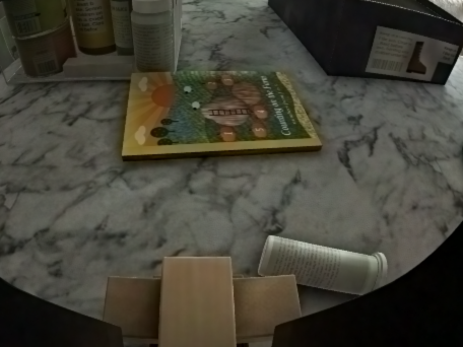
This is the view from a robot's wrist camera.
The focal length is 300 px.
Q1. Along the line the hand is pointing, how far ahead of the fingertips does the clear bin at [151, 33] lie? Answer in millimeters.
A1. Close to 252 mm.

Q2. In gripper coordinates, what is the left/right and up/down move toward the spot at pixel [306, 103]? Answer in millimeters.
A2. Aligning the claw with the spot at pixel [306, 103] in the gripper frame takes 135 mm to the right and 91 mm up.

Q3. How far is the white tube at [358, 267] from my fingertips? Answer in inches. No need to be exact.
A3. Approximately 5 in.

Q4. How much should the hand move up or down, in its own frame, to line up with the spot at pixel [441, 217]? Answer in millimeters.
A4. The gripper's vertical error to the spot at pixel [441, 217], expressed in its own frame, is 18 mm down.

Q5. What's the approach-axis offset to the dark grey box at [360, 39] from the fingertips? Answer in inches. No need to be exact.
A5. About 11 in, forward only.

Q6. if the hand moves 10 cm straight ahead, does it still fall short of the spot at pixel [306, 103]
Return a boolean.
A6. True

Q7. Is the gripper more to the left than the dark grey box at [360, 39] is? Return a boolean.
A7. True

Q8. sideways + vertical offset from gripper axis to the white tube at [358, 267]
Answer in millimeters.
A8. Shift 107 mm to the right and 23 mm down.

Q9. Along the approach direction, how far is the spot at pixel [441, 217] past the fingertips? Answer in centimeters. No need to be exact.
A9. 14 cm more.

